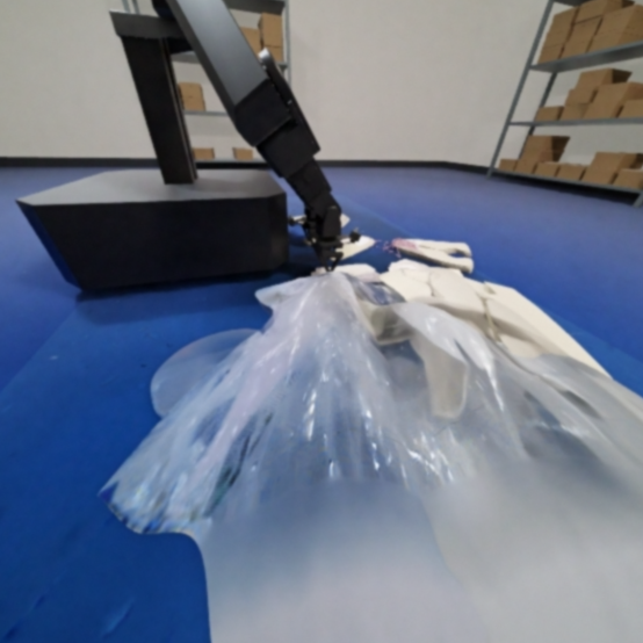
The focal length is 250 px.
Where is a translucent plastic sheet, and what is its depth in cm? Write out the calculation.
Location: (241, 476)
Edges: (142, 533), (414, 467)
Size in pixels = √((414 − 142)² + (533 − 467)²) = 280 px
Physical size ≈ 29.3 cm
Distance = focal length × physical size ÷ size in pixels = 250 × 29.3 ÷ 280 = 26.2 cm
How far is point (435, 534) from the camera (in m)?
0.250
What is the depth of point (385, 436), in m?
0.316
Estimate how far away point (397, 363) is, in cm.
42.1
